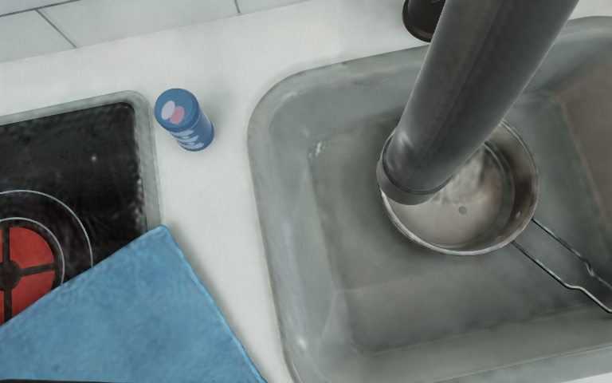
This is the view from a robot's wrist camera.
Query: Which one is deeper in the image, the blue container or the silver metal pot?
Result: The silver metal pot.
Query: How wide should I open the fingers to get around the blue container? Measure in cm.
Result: Something like 2.1 centimetres.
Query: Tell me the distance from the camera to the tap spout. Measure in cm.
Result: The camera is 7.3 centimetres from the tap spout.
